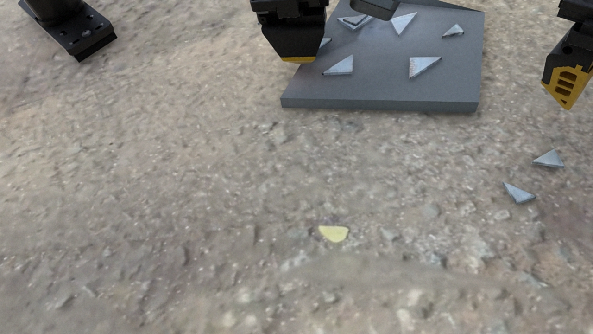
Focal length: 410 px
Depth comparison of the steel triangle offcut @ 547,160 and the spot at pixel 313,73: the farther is the spot at pixel 313,73.
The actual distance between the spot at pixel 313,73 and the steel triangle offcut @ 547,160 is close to 9.3 inches.
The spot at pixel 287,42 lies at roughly 15.4 inches from the camera.
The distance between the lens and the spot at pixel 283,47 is 15.6 inches.
